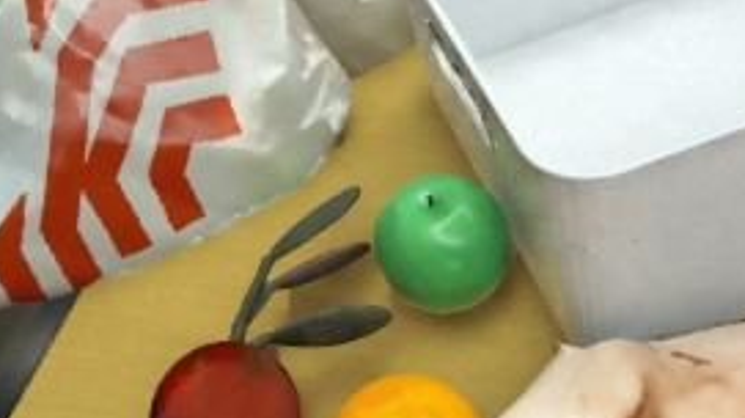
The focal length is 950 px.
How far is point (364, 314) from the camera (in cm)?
50.9
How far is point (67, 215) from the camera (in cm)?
62.5
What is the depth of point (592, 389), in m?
0.432
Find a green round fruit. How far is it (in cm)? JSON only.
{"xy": [416, 240], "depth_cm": 50.9}
